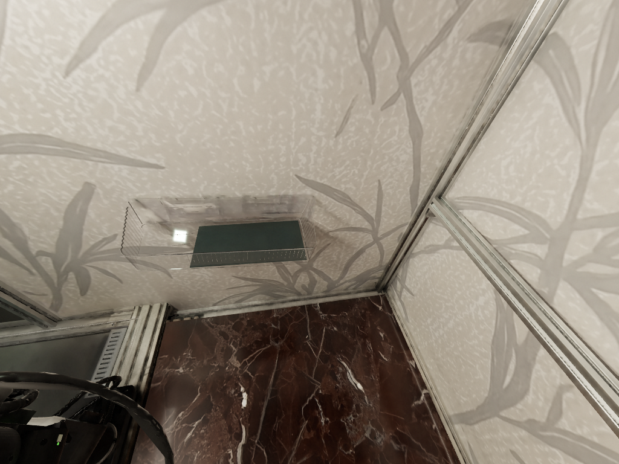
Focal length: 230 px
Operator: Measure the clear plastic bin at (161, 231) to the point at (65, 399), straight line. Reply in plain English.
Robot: About 484 mm, straight-line.
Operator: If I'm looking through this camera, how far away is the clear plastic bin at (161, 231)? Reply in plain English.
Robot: 478 mm from the camera.
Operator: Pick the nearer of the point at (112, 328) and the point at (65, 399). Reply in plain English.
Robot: The point at (65, 399), I think.
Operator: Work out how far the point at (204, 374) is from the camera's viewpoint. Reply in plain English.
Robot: The depth is 587 mm.
